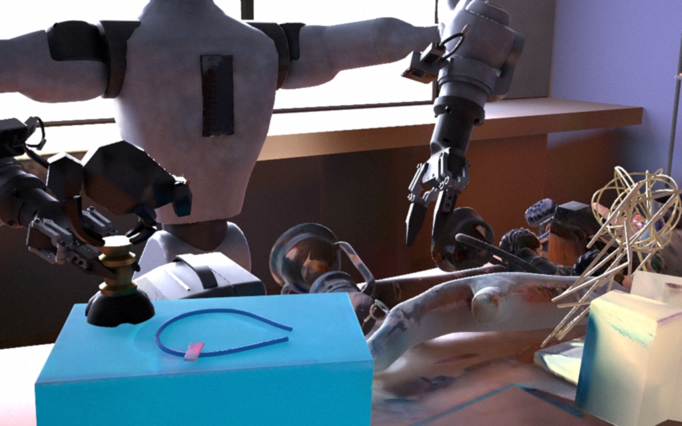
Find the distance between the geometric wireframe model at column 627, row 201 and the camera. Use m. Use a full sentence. Relative to the camera, the geometric wireframe model at column 627, row 201 sits at a depth of 1.105 metres.
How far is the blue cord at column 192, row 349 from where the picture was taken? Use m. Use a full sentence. The range from the camera to the blue cord at column 192, row 349 is 0.816 metres.
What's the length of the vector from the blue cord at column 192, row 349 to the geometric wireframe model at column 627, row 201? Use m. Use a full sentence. The straight-line distance between the blue cord at column 192, row 349 and the geometric wireframe model at column 627, row 201 is 0.643 metres.
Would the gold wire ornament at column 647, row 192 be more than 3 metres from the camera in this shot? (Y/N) N
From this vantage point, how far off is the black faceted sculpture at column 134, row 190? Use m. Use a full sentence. Looking through the camera, the black faceted sculpture at column 134, row 190 is about 0.848 metres away.
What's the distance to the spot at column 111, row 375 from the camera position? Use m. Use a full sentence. The distance between the camera and the spot at column 111, row 375 comes out to 0.772 metres.
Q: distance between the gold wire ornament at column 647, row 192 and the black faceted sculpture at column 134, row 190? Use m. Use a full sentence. In the real scene, the gold wire ornament at column 647, row 192 and the black faceted sculpture at column 134, row 190 are separated by 0.876 metres, point to point.
